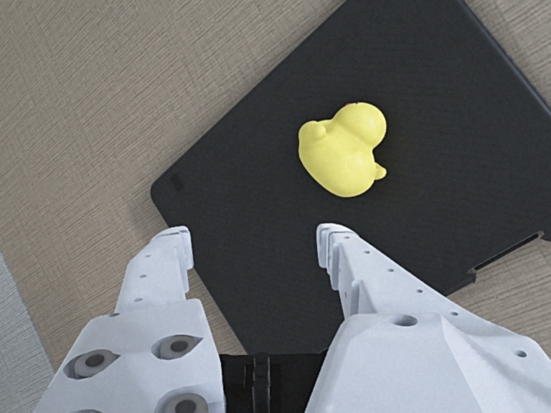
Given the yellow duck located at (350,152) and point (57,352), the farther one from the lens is point (57,352).
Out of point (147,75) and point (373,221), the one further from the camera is point (147,75).
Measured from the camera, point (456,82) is 15.2 cm away.
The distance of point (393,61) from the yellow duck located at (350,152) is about 4.3 cm.
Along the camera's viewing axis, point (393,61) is 15.9 cm out.
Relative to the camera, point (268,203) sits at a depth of 18.7 cm.
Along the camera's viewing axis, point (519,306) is 17.0 cm out.
